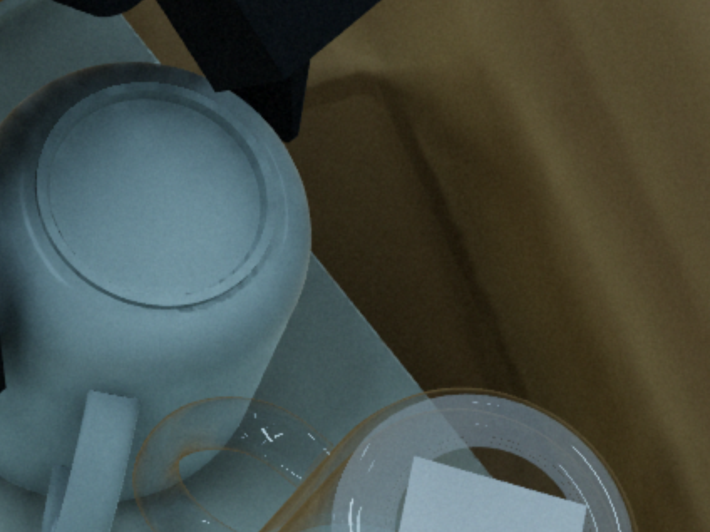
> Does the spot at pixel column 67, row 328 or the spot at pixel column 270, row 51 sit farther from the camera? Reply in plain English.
It's the spot at pixel column 67, row 328.
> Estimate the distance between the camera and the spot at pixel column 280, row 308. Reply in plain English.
Approximately 67.2 cm.
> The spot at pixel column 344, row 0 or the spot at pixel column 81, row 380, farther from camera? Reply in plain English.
The spot at pixel column 81, row 380 is deeper.
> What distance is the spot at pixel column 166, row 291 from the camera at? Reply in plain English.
The spot at pixel column 166, row 291 sits about 66.0 cm away.
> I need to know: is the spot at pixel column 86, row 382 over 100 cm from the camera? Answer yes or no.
no
